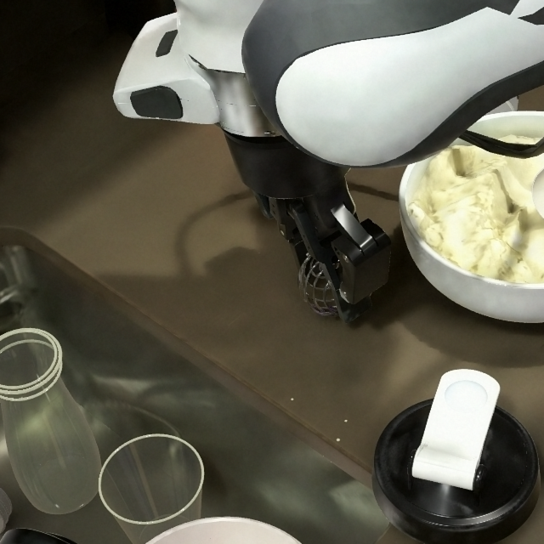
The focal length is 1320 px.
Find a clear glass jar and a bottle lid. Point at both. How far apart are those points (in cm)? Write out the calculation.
Clear glass jar: pixel (33, 402), depth ≈ 92.4 cm
Bottle lid: pixel (462, 459), depth ≈ 72.4 cm
Gap across the image ≈ 27.2 cm
Depth gap = 92.4 - 72.4 = 20.0 cm
Distance = √(gap across the image² + depth gap²) = √(27.2² + 20.0²) = 33.8 cm
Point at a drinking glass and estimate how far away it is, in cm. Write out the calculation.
Location: (167, 490)
Opposite edges: (104, 506), (202, 463)
Apparent size = √((202 - 104)² + (506 - 463)²) = 107 px
True size ≈ 7.5 cm
Distance = focal length · true size / apparent size = 1320 · 7.5 / 107 = 92.5 cm
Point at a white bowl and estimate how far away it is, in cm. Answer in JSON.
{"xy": [507, 297], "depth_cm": 79.1}
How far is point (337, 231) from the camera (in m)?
0.807
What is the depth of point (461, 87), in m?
0.538
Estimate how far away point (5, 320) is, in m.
1.020
